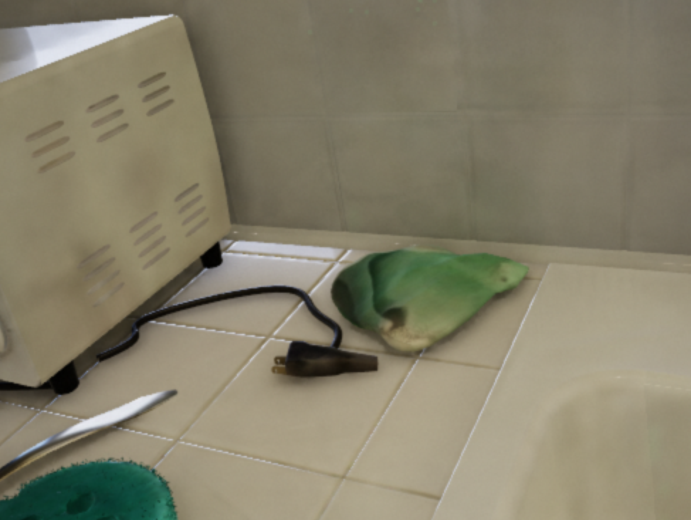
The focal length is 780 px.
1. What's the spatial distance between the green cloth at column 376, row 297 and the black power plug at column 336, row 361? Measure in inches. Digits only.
2.6
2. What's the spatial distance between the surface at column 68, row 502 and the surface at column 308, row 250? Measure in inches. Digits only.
13.1
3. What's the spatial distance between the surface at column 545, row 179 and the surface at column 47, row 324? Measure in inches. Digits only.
13.8
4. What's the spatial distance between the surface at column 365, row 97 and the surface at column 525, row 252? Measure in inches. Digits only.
6.6
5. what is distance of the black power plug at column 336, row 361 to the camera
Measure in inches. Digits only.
19.2
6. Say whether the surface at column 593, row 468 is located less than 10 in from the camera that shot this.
no
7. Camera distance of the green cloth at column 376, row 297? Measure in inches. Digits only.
21.1
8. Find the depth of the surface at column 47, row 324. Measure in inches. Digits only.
19.3
